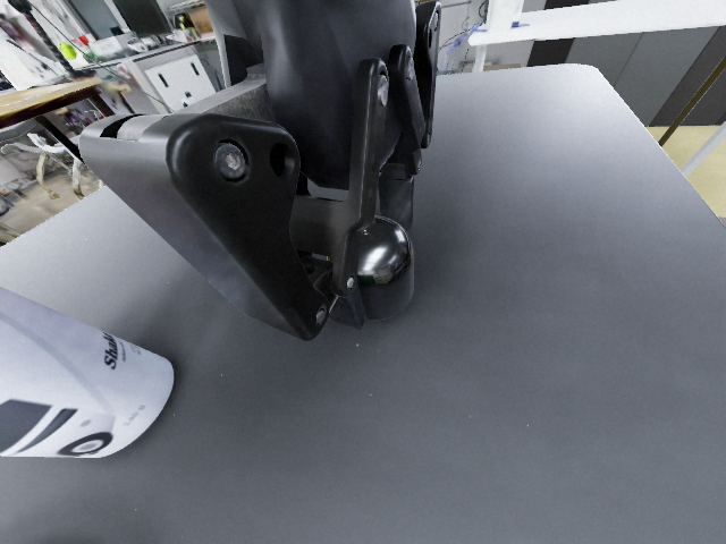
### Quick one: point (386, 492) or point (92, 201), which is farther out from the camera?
Point (92, 201).

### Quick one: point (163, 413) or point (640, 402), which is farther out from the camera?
Point (163, 413).

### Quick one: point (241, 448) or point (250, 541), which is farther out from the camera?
Point (241, 448).

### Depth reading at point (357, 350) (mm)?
140 mm.

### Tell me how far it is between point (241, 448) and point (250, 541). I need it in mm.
34 mm.

